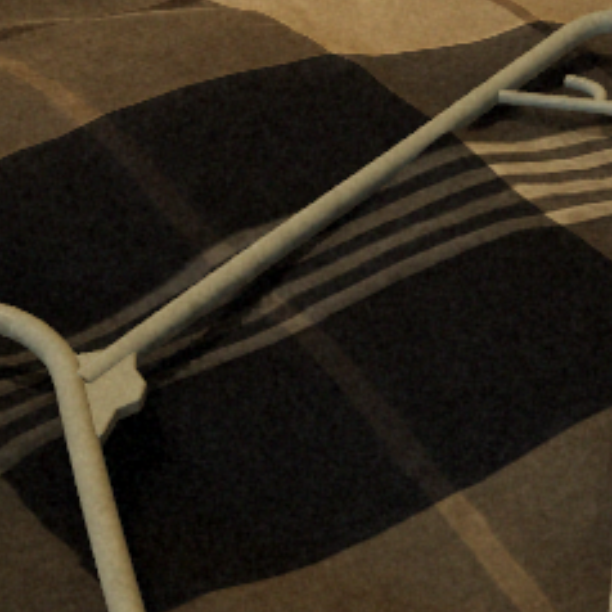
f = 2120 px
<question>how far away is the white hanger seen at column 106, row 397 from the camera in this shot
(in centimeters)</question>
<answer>Close to 47.1 cm.</answer>
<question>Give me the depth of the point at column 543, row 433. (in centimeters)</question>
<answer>47.7 cm.</answer>
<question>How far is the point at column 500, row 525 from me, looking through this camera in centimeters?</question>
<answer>Close to 46.3 cm.</answer>
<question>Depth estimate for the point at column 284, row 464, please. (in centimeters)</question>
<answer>I'd say 47.8 cm.</answer>
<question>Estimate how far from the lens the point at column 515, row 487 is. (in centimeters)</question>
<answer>The camera is 47.0 cm from the point at column 515, row 487.</answer>
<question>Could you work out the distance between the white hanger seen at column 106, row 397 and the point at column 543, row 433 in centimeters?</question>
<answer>Somewhere around 9.8 cm.</answer>
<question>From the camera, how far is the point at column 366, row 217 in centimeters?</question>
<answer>53.7 cm.</answer>
